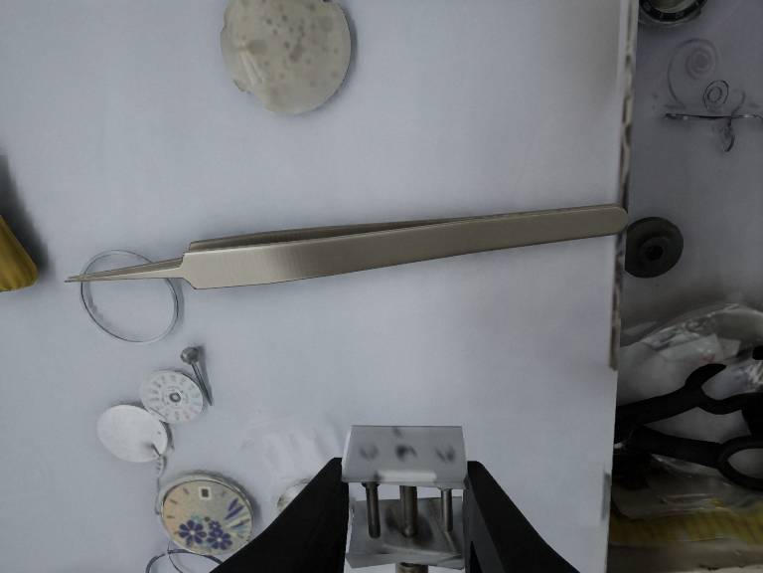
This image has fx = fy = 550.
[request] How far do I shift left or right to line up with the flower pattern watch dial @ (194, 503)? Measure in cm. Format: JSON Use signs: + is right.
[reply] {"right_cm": -6.5}
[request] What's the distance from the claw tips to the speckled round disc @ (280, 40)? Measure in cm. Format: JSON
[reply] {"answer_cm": 9.7}
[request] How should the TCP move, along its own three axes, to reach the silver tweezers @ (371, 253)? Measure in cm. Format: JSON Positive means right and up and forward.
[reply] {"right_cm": -0.9, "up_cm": 3.8, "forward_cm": 3.3}
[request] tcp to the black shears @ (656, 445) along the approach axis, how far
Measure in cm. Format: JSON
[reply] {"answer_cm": 18.0}
